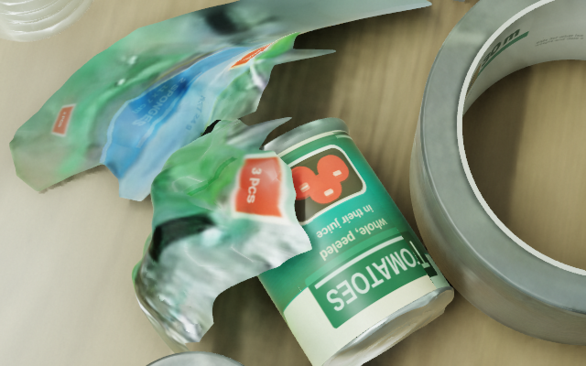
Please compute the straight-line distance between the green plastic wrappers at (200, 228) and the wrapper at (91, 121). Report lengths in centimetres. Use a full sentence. As the crow flies, the green plastic wrappers at (200, 228) to the wrapper at (91, 121) is 7.3 centimeters.
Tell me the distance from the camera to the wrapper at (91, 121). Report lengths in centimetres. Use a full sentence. The estimated depth of the wrapper at (91, 121) from the camera is 37.5 centimeters.
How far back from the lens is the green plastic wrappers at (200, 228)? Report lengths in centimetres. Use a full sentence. From where the picture was taken, the green plastic wrappers at (200, 228) are about 32.2 centimeters away.
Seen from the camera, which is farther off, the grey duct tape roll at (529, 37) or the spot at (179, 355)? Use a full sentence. Between the spot at (179, 355) and the grey duct tape roll at (529, 37), the one that lies farther from the camera is the grey duct tape roll at (529, 37).
